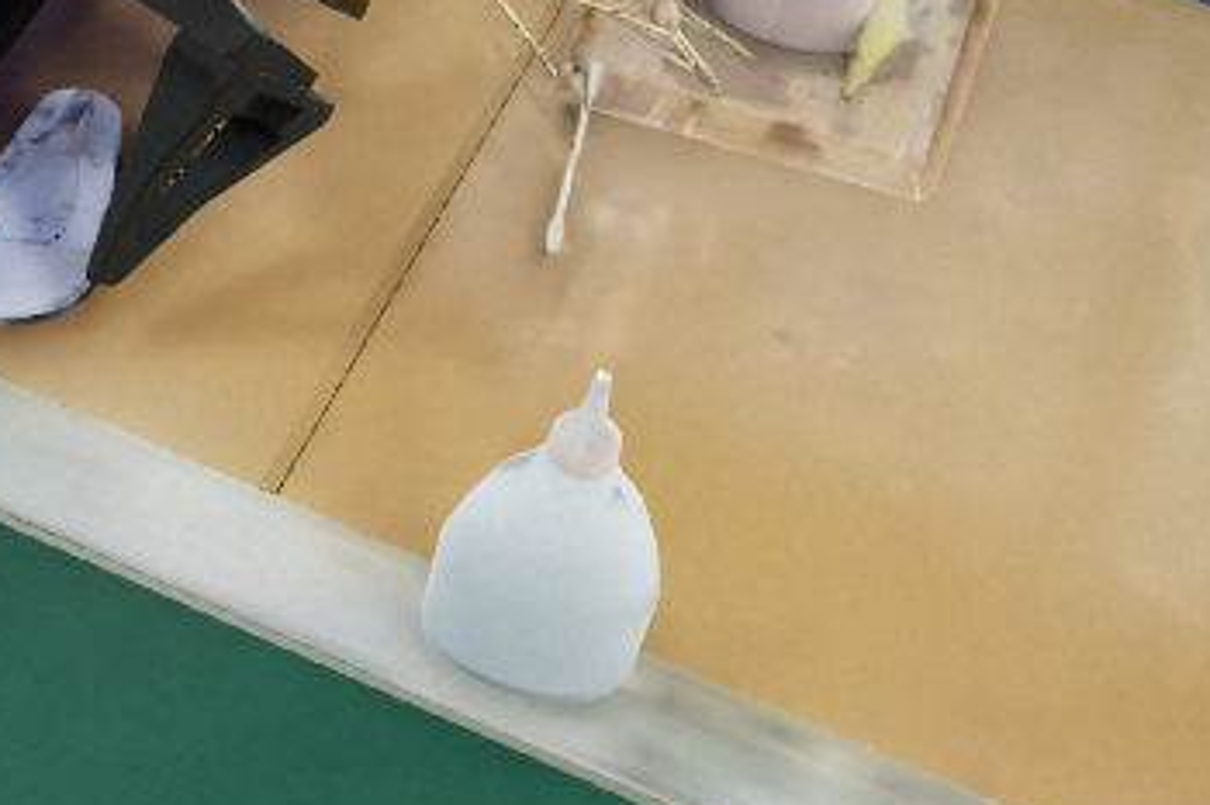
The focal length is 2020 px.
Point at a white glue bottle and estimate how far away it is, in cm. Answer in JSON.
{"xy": [565, 561], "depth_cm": 45.7}
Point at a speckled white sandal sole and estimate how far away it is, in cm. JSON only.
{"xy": [15, 250], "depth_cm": 57.4}
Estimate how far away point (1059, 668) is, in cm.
52.7
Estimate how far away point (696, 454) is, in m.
0.561
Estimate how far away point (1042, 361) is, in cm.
59.8
